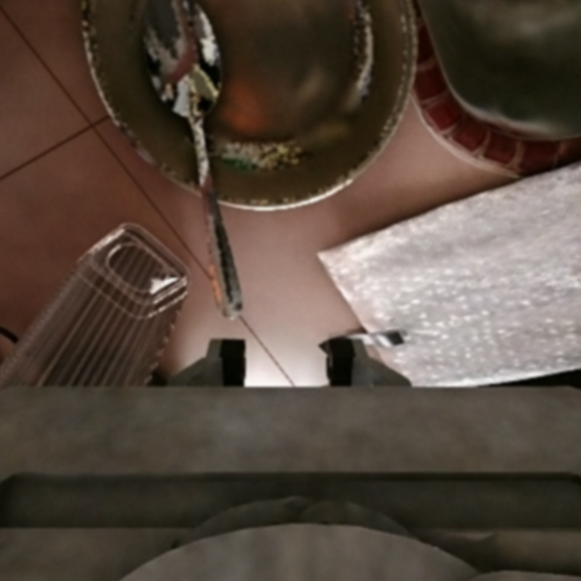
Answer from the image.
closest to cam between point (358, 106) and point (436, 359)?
point (358, 106)

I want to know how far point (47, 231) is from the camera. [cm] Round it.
36

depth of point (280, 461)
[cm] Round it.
12

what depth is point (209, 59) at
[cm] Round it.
25

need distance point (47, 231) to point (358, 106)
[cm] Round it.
26

